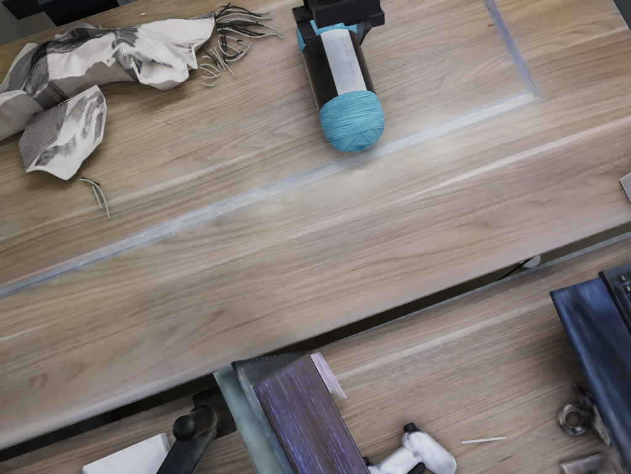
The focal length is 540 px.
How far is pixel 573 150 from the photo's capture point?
0.960 metres

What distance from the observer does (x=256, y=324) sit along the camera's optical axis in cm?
91.0

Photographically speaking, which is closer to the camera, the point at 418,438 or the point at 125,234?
the point at 418,438

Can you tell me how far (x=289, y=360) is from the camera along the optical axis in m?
0.732

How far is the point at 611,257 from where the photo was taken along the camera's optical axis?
982 mm

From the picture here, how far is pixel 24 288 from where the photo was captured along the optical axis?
94.4 centimetres

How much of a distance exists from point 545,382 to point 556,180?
35.1 cm

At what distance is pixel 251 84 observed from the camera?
40.14 inches

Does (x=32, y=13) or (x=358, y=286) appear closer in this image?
(x=358, y=286)

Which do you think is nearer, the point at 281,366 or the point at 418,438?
the point at 281,366

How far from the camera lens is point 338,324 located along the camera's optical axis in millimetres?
904

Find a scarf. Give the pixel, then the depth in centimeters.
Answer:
[156,54], 97.7 centimeters

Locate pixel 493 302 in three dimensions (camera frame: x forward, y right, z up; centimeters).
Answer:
(97.2, 31.9, -11.7)

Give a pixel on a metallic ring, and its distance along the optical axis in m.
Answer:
(564, 410), 0.912 m

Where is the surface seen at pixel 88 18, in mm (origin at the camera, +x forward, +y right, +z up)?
(1071, -448, 430)

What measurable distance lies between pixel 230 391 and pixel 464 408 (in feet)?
1.820

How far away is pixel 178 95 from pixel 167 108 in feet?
0.107

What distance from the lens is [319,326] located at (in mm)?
905

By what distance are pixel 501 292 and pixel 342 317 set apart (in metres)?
0.299
